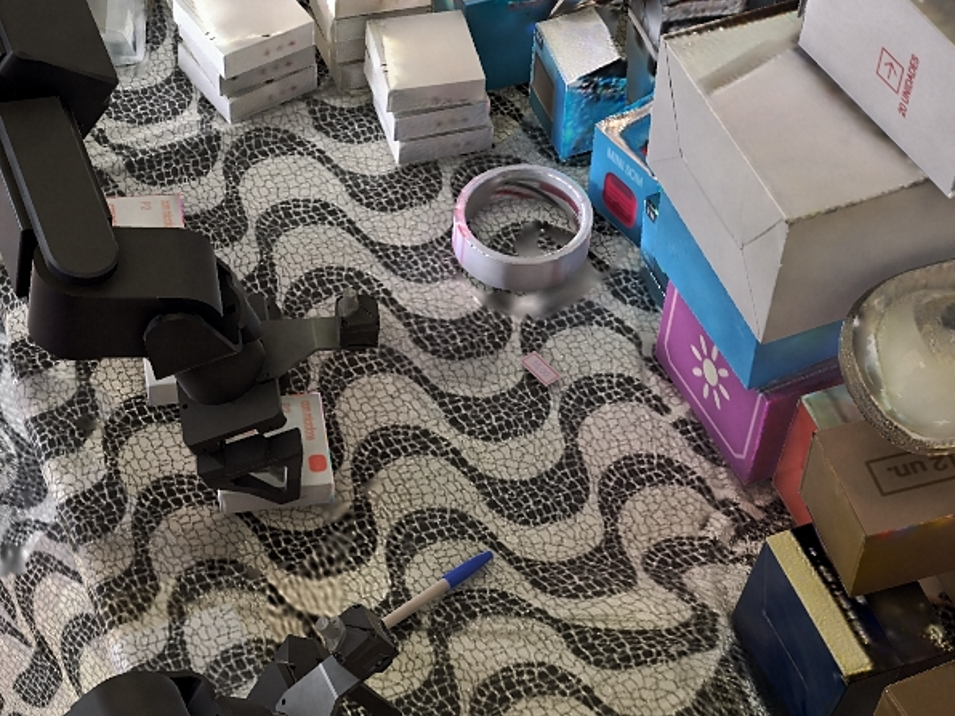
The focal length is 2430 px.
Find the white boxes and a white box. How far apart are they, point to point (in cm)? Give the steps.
White boxes: pixel (433, 55), depth: about 176.8 cm
White box: pixel (949, 80), depth: about 135.2 cm
Difference in the image plane: about 29.8 cm
Depth difference = 176.8 - 135.2 = 41.6 cm
Distance = sqrt(difference in the image plane^2 + depth difference^2) = sqrt(29.8^2 + 41.6^2) = 51.2 cm
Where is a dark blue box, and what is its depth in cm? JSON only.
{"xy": [822, 635], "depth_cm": 143.7}
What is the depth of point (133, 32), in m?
1.86
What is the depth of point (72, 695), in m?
2.10
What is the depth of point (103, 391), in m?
1.65
